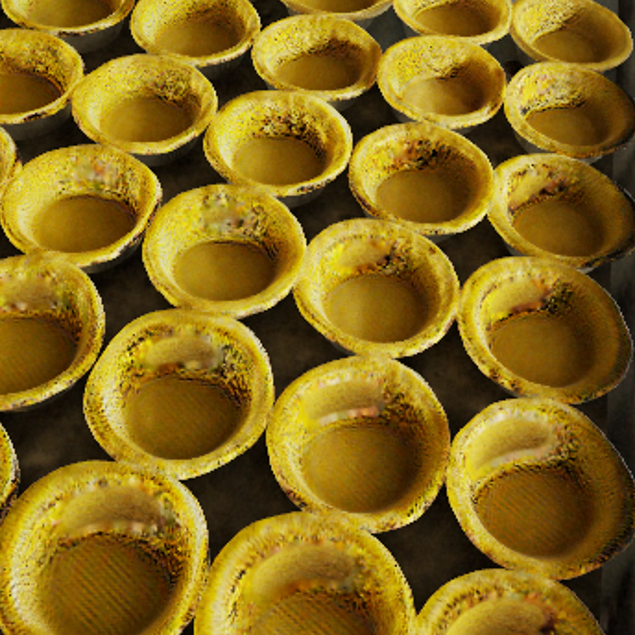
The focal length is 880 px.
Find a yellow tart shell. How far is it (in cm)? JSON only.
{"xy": [569, 21], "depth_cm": 47.3}
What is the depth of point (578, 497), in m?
0.30
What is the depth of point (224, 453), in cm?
28.5
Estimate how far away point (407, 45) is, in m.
0.43
